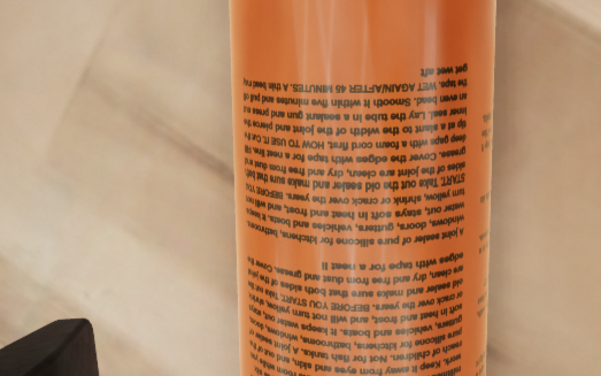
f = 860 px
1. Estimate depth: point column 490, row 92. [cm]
It's about 15.0cm away.
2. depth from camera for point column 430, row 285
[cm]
The depth is 14.6cm.
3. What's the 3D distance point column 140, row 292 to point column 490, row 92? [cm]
Best guess: 10.0cm.
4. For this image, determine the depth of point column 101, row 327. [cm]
Point column 101, row 327 sits about 21.0cm away.
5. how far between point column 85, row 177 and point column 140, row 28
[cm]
Approximately 3.9cm.
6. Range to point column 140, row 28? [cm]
Around 19.1cm.
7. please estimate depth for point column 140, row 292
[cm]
Point column 140, row 292 sits about 20.6cm away.
